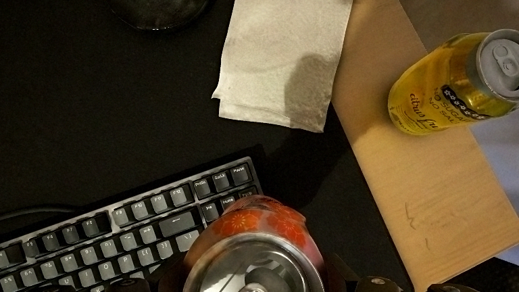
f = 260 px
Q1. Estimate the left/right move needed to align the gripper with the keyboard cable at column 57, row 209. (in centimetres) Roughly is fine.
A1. 21 centimetres left

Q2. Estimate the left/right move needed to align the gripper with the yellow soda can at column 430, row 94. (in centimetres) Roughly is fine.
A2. 15 centimetres right

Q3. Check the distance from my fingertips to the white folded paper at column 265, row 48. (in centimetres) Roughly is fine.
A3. 24 centimetres

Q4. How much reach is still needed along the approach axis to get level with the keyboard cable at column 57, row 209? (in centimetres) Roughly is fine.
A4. 15 centimetres

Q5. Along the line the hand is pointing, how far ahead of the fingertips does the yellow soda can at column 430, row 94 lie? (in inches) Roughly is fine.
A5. 3 inches

